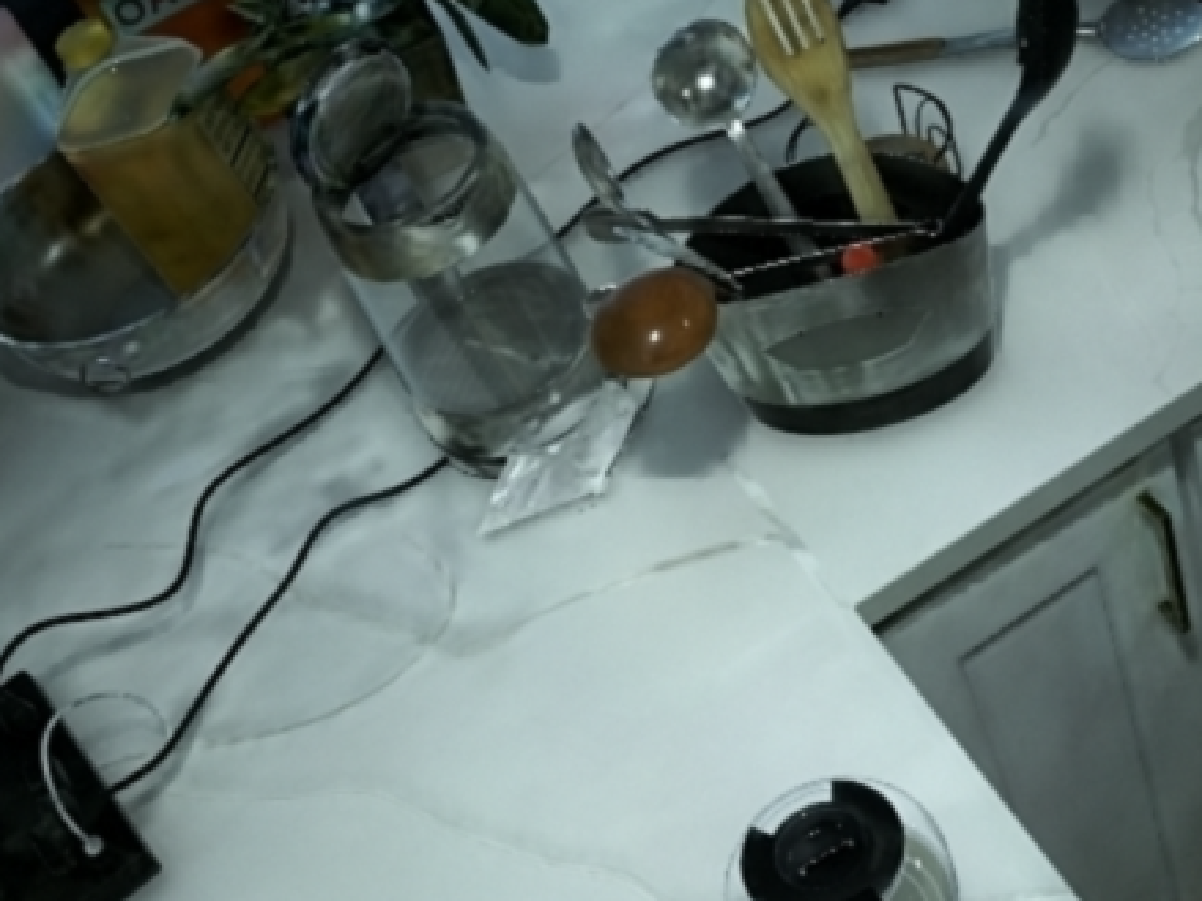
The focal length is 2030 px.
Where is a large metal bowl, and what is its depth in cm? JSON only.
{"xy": [121, 316], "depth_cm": 169.1}
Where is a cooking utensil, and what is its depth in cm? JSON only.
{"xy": [1178, 36], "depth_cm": 155.2}
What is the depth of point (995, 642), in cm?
144.9
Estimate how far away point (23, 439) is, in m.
1.633
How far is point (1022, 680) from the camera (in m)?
1.497
